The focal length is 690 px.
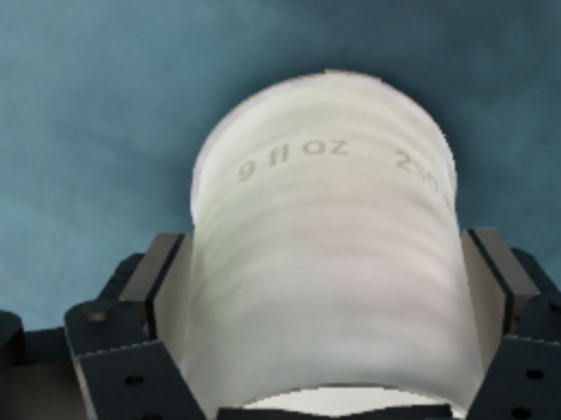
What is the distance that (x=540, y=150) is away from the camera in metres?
0.174

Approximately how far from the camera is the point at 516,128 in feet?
0.557

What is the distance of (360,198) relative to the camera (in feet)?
0.421

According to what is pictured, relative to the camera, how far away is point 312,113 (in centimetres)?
14.7

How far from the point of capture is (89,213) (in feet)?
0.615

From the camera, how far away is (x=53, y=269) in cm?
20.0

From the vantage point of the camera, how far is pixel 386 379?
0.100 metres

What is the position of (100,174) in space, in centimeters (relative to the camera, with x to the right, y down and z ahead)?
(-4.8, -0.9, 18.0)

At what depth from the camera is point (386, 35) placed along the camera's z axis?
0.156 metres

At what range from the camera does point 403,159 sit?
5.58 inches

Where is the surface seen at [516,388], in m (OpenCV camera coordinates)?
(0.028, 0.022, 0.080)

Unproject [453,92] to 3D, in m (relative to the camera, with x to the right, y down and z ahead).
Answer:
(0.042, -0.029, 0.164)
